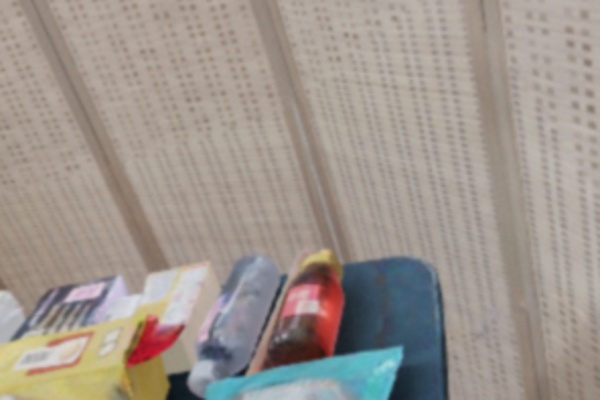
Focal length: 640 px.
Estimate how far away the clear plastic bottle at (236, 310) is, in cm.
61.7
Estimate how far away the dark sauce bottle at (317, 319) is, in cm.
58.6
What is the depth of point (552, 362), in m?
0.99
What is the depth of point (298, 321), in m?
0.55
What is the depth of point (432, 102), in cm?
92.5
